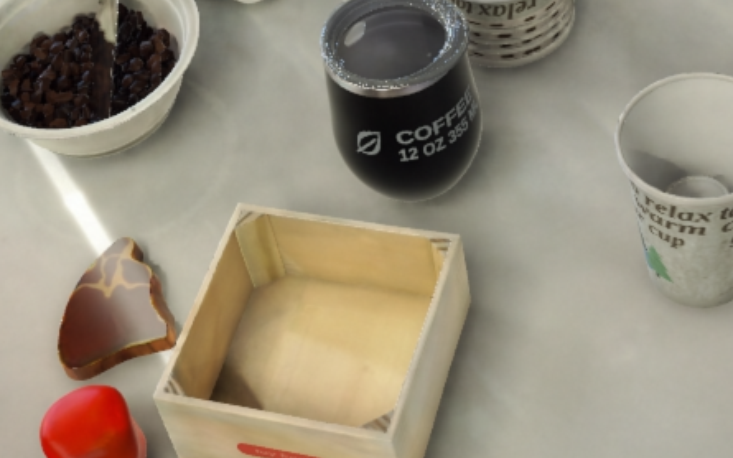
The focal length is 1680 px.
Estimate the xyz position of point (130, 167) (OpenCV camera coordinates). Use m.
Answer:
(-0.150, -0.039, 1.073)

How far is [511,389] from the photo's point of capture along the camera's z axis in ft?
3.05

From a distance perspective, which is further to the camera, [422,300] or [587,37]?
[587,37]

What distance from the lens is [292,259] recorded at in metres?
0.98

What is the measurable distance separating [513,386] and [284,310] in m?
0.14

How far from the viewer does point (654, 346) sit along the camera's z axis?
932 millimetres

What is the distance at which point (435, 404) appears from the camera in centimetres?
92.2

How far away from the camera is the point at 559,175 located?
101.6 centimetres

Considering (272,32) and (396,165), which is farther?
(272,32)

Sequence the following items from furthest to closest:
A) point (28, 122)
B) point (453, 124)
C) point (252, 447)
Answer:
point (28, 122), point (453, 124), point (252, 447)

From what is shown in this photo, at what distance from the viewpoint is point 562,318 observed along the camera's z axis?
37.52 inches

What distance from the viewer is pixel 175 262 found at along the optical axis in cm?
102.0

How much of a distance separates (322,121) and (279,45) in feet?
0.25

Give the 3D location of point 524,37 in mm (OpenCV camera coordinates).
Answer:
(100, -121, 1056)

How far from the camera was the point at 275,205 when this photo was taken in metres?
1.04

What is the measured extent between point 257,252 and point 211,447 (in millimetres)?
122

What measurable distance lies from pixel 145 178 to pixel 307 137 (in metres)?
0.10
